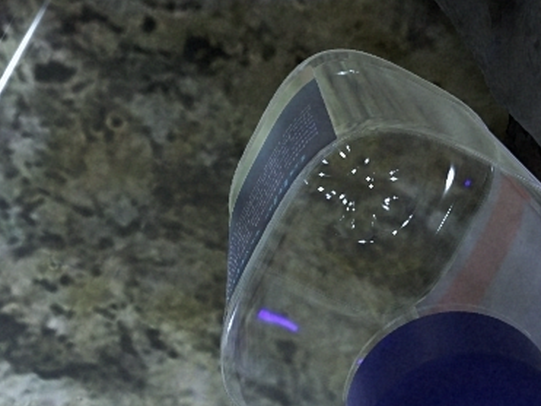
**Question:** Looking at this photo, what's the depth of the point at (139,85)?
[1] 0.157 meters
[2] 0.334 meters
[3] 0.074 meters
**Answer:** [2] 0.334 meters

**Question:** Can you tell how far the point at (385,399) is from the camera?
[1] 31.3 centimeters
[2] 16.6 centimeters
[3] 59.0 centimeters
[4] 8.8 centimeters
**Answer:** [2] 16.6 centimeters

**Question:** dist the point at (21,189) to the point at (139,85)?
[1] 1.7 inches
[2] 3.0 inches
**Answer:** [1] 1.7 inches

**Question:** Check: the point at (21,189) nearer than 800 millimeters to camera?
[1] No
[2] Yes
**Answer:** [2] Yes

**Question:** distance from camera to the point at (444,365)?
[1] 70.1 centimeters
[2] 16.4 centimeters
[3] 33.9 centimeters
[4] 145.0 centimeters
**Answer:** [2] 16.4 centimeters

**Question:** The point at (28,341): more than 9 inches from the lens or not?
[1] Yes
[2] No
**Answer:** [1] Yes

